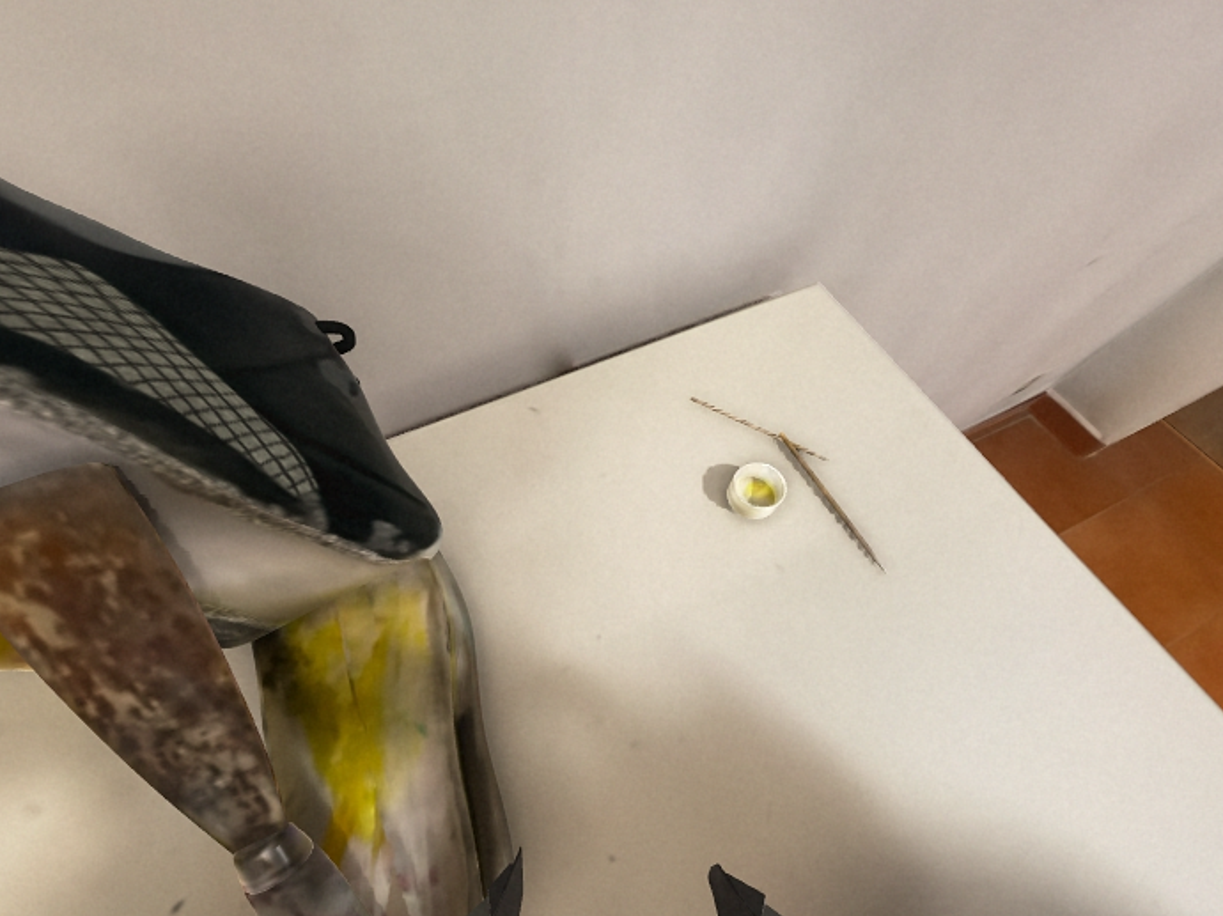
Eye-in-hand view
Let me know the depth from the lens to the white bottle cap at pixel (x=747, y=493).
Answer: 274 mm.
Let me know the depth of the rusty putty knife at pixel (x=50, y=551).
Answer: 107 mm.
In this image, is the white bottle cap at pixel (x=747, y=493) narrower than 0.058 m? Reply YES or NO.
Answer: YES.
